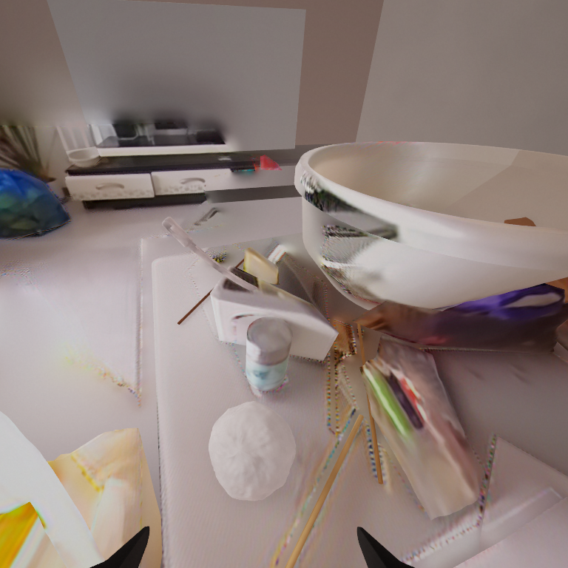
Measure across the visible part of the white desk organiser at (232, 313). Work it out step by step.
Real span ≈ 8.5 cm
Endpoints: (217, 332), (252, 275)
Span in the image = √((252 - 217)² + (332 - 275)²) = 67 px
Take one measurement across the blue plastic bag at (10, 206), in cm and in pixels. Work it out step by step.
Real span ≈ 37.3 cm
Endpoints: (10, 169), (10, 238)
Span in the image = 238 - 169 = 69 px
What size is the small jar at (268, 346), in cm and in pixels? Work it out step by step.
Real span ≈ 8.2 cm
Endpoints: (265, 391), (271, 316)
Span in the image = √((271 - 265)² + (391 - 316)²) = 75 px
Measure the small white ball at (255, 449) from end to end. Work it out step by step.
Real span ≈ 6.4 cm
Endpoints: (213, 466), (293, 436)
Span in the image = √((293 - 213)² + (466 - 436)²) = 85 px
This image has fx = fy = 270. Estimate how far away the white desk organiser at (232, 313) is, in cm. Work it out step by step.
Depth = focal length × real span / span in the image = 270 × 8.5 / 67 = 34.3 cm
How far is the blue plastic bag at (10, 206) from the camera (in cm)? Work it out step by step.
Depth = focal length × real span / span in the image = 270 × 37.3 / 69 = 146.0 cm
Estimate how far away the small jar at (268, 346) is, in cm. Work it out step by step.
Depth = focal length × real span / span in the image = 270 × 8.2 / 75 = 29.5 cm
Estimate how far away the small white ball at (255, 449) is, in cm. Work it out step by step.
Depth = focal length × real span / span in the image = 270 × 6.4 / 85 = 20.3 cm
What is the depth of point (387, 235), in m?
0.222
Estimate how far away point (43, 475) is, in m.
0.258
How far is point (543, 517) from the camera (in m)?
0.206
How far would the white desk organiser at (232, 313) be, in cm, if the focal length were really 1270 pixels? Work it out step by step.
Depth = focal length × real span / span in the image = 1270 × 8.5 / 67 = 161.1 cm
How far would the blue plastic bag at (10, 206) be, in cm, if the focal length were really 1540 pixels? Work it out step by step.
Depth = focal length × real span / span in the image = 1540 × 37.3 / 69 = 832.5 cm
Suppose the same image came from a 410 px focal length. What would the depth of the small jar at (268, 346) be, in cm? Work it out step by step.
Depth = focal length × real span / span in the image = 410 × 8.2 / 75 = 44.8 cm
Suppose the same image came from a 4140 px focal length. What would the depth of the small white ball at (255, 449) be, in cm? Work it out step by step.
Depth = focal length × real span / span in the image = 4140 × 6.4 / 85 = 311.7 cm
